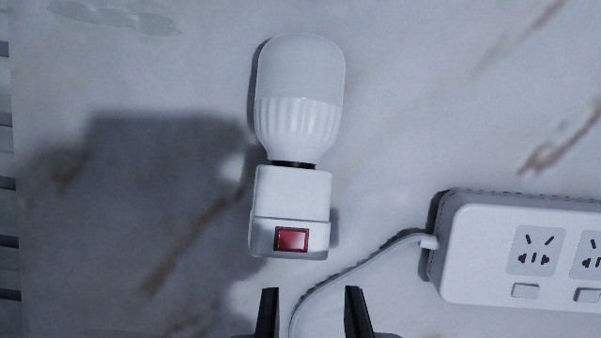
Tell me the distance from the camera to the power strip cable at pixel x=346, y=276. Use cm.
Around 27.9 centimetres

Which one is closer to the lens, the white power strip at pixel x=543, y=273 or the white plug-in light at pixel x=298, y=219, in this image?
The white plug-in light

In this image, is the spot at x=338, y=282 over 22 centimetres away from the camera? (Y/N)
Y

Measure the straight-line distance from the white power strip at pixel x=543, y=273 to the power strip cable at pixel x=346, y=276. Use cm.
Around 12.8 centimetres

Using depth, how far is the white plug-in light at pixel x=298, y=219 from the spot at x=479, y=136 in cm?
Around 14.2 centimetres

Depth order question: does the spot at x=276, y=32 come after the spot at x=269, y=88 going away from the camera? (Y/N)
Y

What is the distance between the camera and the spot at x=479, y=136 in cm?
Around 25.6 centimetres

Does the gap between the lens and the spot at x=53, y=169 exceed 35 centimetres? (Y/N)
N

